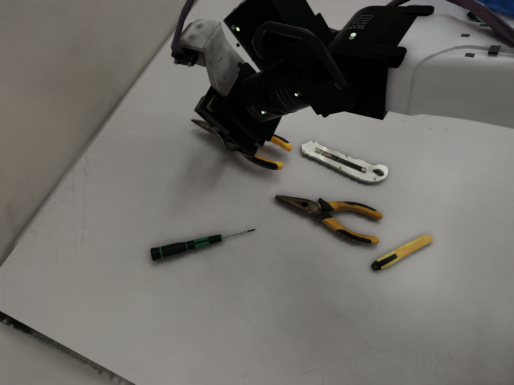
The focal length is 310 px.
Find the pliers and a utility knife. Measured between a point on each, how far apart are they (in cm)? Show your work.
Pliers: at (331, 222), depth ≈ 45.7 cm
Utility knife: at (348, 166), depth ≈ 49.9 cm
Offset in the image plane ≈ 9.3 cm
Depth offset = 49.9 − 45.7 = 4.2 cm
Straight-line distance = √(offset in the image plane² + depth offset²) = √(9.3² + 4.2²) = 10.2 cm
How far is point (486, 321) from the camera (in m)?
0.436
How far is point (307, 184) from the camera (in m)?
0.492
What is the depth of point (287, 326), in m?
0.418
